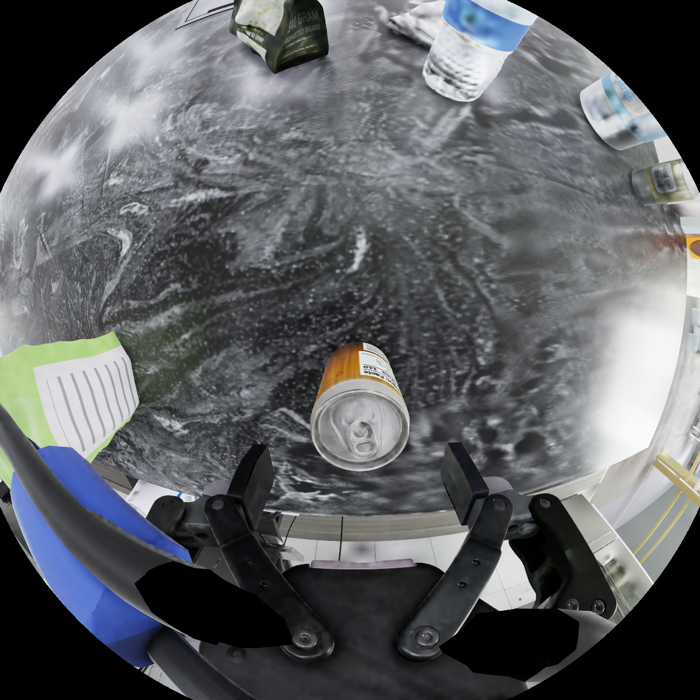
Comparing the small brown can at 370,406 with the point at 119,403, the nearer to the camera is the small brown can at 370,406.
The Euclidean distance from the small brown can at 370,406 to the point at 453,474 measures six centimetres.
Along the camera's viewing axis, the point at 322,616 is four centimetres out.
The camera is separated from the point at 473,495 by eight centimetres.
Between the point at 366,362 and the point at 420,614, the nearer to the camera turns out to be the point at 420,614.
